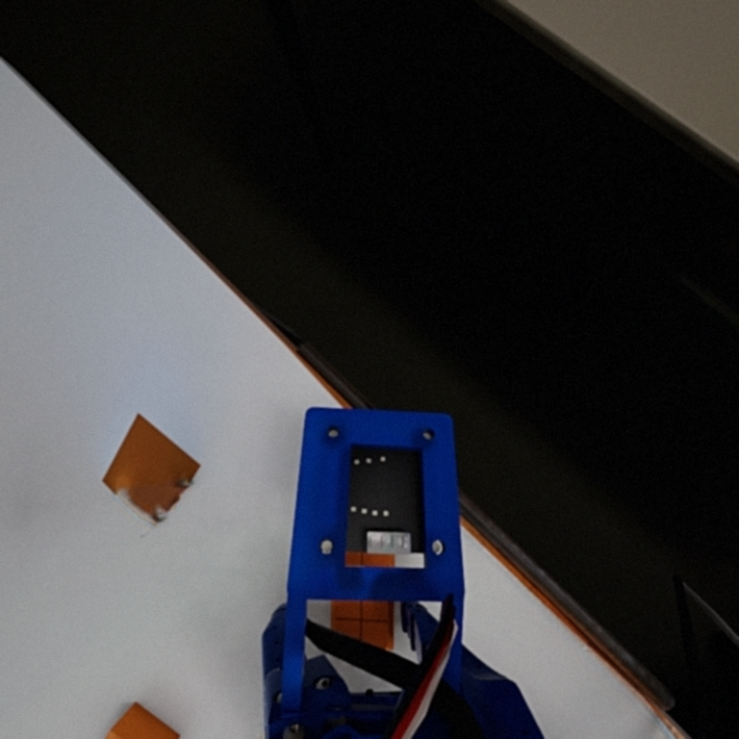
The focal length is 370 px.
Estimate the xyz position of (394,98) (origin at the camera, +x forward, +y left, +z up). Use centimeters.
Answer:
(102.3, -6.7, 74.2)

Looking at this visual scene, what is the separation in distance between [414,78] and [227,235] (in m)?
0.67

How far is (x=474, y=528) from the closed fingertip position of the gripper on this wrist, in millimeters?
72

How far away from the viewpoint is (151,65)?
43.23 inches

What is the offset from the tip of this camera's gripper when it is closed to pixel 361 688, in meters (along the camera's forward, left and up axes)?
(0.032, 0.006, -0.065)

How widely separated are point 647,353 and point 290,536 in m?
1.00

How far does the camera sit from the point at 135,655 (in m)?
0.21

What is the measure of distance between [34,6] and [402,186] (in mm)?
1303

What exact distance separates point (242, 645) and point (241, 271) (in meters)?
0.95

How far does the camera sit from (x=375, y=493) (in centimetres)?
10.5

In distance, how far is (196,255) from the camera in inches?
9.23

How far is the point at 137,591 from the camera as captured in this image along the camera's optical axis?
0.22 metres

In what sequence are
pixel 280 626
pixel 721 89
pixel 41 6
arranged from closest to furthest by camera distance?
pixel 280 626 → pixel 721 89 → pixel 41 6

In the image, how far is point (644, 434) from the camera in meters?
0.88

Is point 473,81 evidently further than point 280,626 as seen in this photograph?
Yes

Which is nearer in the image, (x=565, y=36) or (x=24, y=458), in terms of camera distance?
(x=24, y=458)

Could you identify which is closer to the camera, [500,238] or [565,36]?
[565,36]

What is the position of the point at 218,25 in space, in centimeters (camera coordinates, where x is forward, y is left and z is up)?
(109.2, 44.1, 100.7)

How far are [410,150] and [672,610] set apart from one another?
1.28m

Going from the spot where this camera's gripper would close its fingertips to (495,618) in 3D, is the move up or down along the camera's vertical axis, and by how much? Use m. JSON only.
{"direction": "down", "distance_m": 0.026}

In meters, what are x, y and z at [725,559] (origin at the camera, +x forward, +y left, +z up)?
(0.843, -0.803, -0.429)

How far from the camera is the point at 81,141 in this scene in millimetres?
250

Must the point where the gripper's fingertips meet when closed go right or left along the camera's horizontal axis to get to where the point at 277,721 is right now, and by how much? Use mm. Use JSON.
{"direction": "left", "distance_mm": 22}

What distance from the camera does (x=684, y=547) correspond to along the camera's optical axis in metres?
0.85

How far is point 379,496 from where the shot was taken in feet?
0.34

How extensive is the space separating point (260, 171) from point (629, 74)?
981 mm

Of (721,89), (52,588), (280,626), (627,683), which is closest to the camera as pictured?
(280,626)
